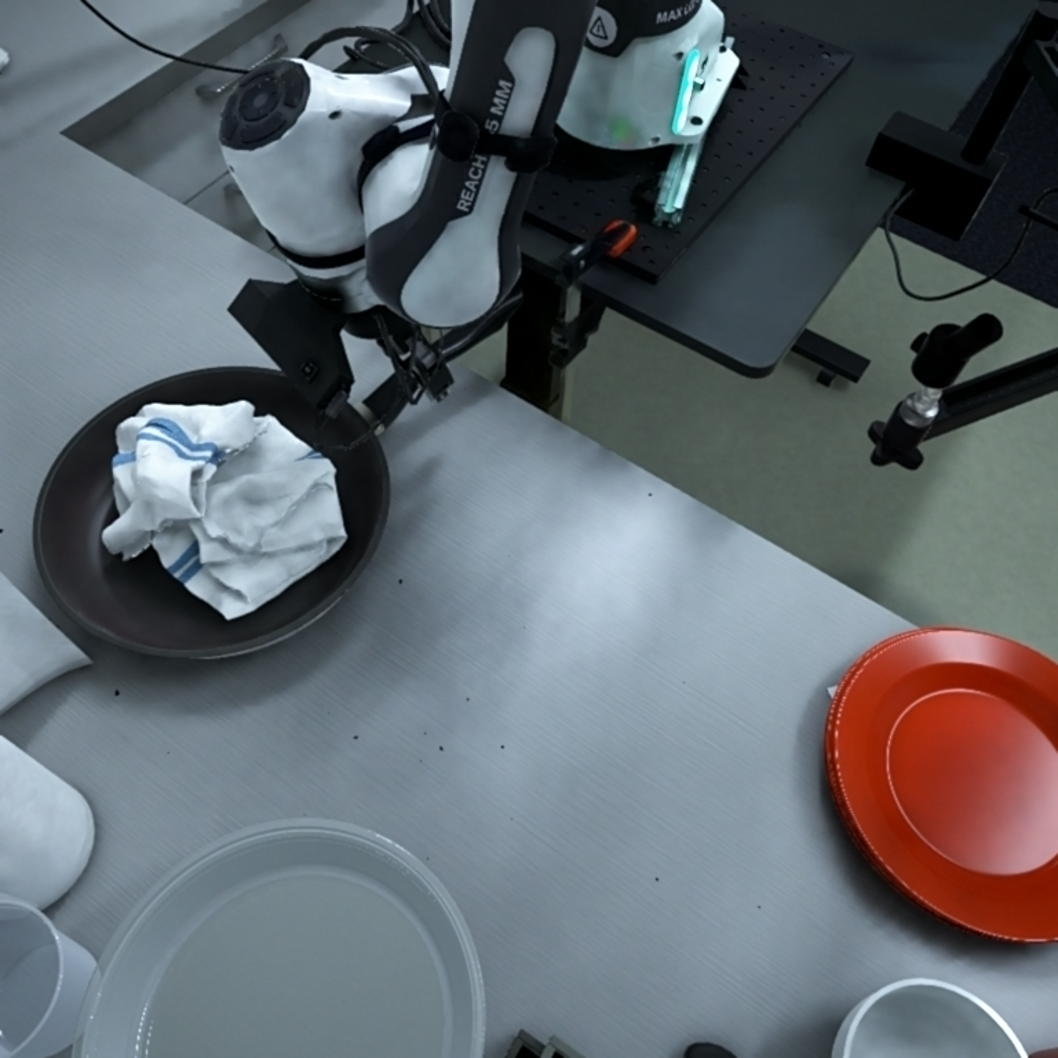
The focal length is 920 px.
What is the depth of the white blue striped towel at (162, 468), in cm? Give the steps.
Actual size ~ 15.4 cm
Opposite edges: (106, 545), (209, 406)
Size in the image = sqrt((209 - 106)**2 + (545 - 406)**2) = 173 px
Distance from the camera = focal length * actual size / size in the image = 920 * 15.4 / 173 = 81.9 cm
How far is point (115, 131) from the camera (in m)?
1.267
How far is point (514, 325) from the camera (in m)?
1.114
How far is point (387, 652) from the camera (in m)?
0.822
